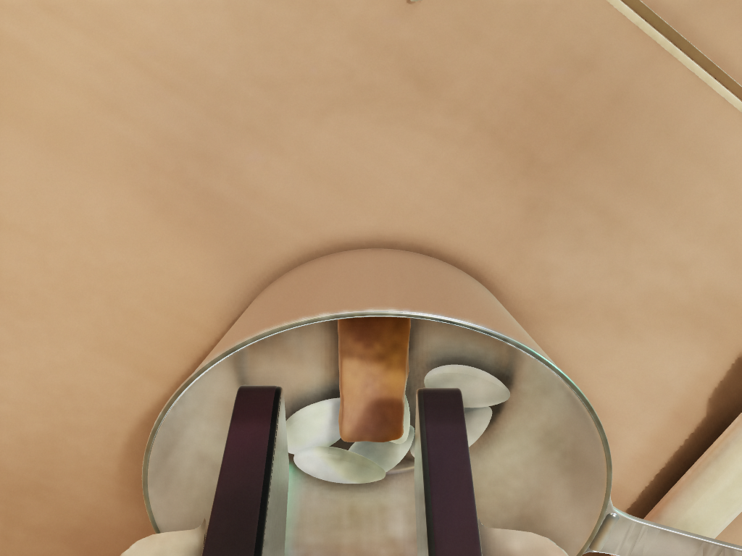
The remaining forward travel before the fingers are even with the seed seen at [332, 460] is 1.4 centimetres.
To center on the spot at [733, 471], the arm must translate right.
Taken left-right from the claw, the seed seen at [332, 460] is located 0.4 centimetres to the left.
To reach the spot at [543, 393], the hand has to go right.
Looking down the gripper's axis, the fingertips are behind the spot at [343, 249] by 2.3 centimetres.
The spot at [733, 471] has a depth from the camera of 15.7 centimetres.
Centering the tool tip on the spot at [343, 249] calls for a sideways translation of 0.1 centimetres to the left.
